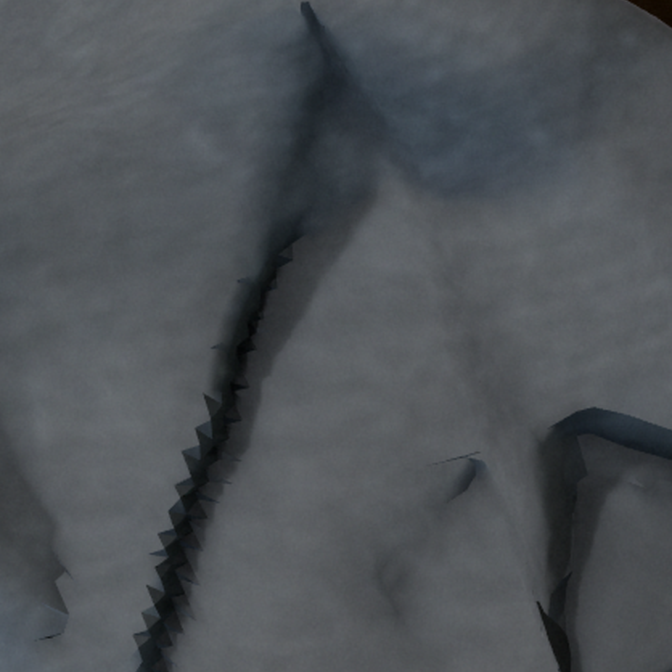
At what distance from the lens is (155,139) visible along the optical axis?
115 millimetres

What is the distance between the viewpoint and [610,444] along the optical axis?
117mm

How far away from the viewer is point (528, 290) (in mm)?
116

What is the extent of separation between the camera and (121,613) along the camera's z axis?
10.6cm

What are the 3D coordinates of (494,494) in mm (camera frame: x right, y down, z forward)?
(13, 13, 106)

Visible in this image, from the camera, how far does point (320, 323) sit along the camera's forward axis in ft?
0.386

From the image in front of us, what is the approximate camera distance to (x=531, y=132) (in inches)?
4.52

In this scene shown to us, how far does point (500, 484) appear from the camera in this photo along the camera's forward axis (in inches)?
4.15

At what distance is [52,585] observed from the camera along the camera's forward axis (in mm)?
108

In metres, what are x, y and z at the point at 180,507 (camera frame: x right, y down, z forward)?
(-0.013, 0.014, 0.108)

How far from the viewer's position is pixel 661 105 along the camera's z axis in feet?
0.382
